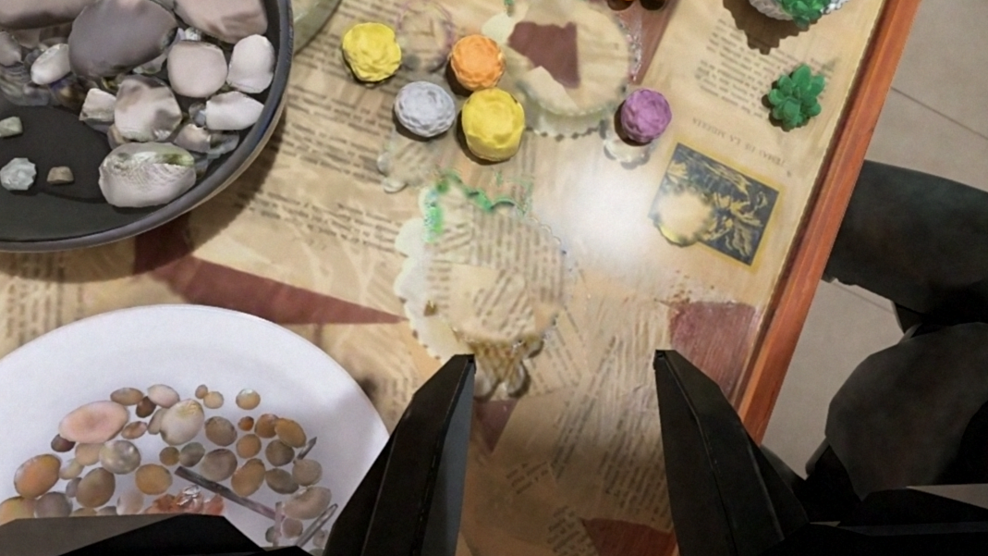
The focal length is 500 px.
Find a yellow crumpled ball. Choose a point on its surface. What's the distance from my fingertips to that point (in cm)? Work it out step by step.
Where the fingertips would meet: pixel (569, 359), depth ≈ 11.8 cm
Yellow crumpled ball: pixel (363, 47), depth ≈ 22.6 cm
Forward = object depth − fingertip depth = 22.6 − 11.8 = 10.8 cm
Right of the fingertips ≈ -9.0 cm
Down from the fingertips ≈ -11.5 cm
Total distance = √(forward² + right² + down²) = √(10.8² + (-9.0)² + (-11.5)²) = 18.2 cm
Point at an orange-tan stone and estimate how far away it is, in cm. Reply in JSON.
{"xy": [28, 483], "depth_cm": 19.0}
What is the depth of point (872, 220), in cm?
36.3
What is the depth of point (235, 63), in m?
0.192
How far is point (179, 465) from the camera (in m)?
0.207
